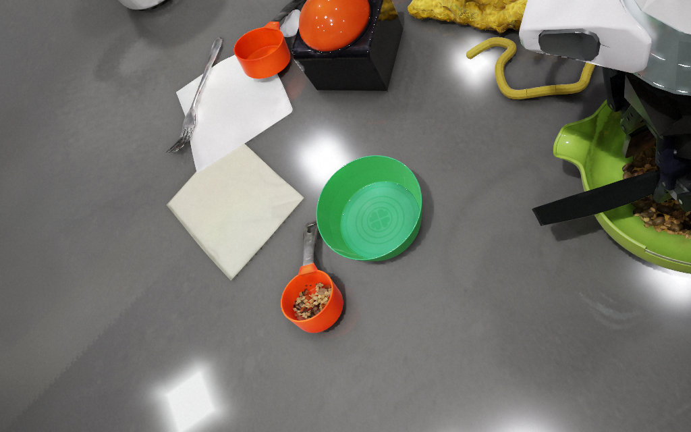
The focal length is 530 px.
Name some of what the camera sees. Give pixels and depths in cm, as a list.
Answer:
- green bowl [384,210]: 60.5 cm
- paper [225,191]: 70.6 cm
- measuring cup [256,62]: 70.6 cm
- black box [353,49]: 61.1 cm

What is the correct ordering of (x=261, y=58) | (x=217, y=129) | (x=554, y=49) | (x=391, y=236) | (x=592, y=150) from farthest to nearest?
(x=217, y=129), (x=261, y=58), (x=391, y=236), (x=592, y=150), (x=554, y=49)

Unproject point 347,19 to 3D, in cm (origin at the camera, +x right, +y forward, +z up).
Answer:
(0.2, 59.8, 22.1)

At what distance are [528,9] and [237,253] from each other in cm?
47.1

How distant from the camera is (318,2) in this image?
604 millimetres

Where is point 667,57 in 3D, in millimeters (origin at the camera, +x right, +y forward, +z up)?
(149, 246, 73)

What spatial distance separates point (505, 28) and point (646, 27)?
399 millimetres

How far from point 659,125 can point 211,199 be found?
21.27 inches

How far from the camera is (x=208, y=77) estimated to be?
0.796 metres

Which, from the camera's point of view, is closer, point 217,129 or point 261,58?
point 261,58

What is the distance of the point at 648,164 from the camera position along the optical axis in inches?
19.83

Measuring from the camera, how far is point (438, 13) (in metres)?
0.655

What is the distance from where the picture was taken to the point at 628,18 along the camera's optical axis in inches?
9.74

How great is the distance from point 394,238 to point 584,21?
0.355 meters

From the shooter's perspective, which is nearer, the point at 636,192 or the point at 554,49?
the point at 554,49

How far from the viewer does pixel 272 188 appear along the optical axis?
0.679 meters

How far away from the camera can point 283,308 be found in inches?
22.41

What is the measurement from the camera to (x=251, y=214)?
0.677 meters
